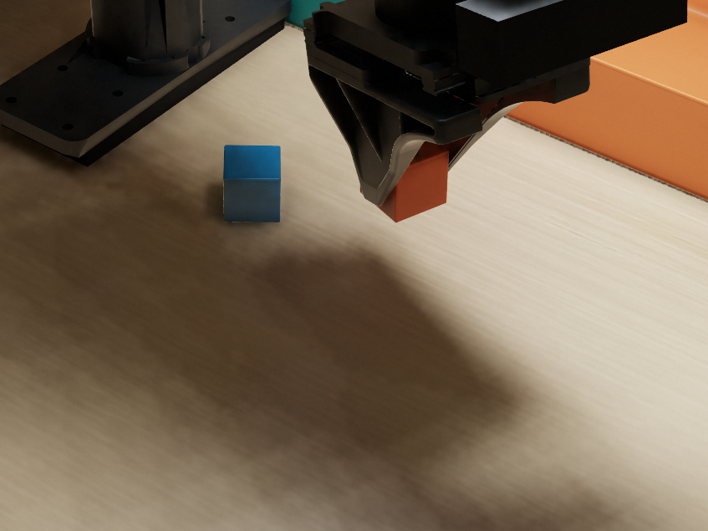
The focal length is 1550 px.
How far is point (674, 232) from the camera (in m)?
0.845
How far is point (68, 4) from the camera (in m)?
0.959
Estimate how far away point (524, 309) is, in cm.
78.6
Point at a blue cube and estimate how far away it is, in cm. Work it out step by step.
Position in the image: (251, 196)
Opposite edges: (252, 145), (252, 222)
Apparent size = 222 − 145 = 77 px
True size ≈ 4.1 cm
Depth = focal length × true size / apparent size = 1550 × 4.1 / 77 = 82.5 cm
